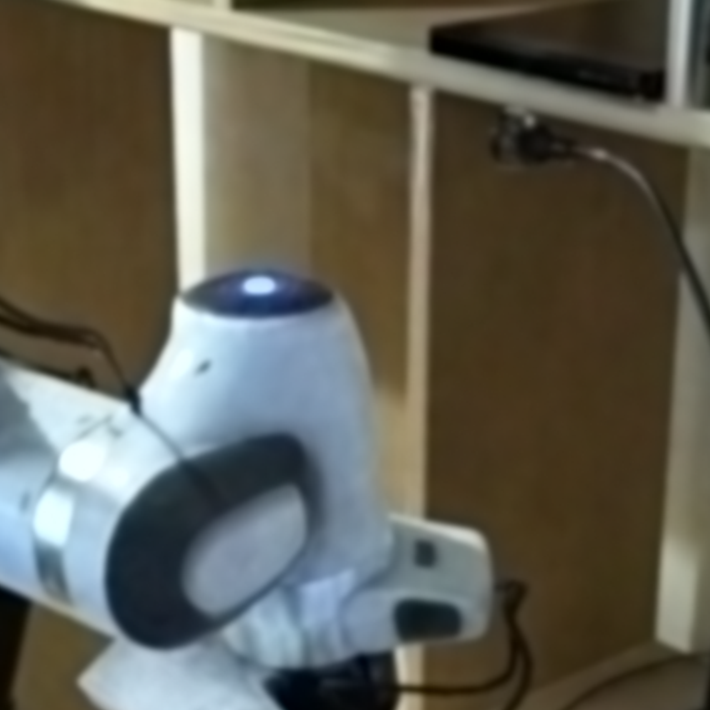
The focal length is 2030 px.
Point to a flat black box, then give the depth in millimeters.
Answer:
(528, 42), 1175 millimeters

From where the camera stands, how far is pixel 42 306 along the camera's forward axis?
1814mm

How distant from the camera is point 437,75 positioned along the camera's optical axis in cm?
122.7

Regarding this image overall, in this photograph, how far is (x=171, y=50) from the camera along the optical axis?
1839mm

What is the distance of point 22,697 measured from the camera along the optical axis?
4.848 feet

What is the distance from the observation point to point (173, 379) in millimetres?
866

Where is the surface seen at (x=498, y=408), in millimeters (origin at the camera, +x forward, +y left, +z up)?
(1345, -95, -36)

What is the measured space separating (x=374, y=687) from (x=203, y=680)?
0.085 metres

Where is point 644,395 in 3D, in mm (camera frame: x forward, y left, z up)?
(1443, -205, -29)

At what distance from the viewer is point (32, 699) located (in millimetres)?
1475

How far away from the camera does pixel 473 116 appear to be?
4.138 feet

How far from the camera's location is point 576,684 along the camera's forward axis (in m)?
1.460
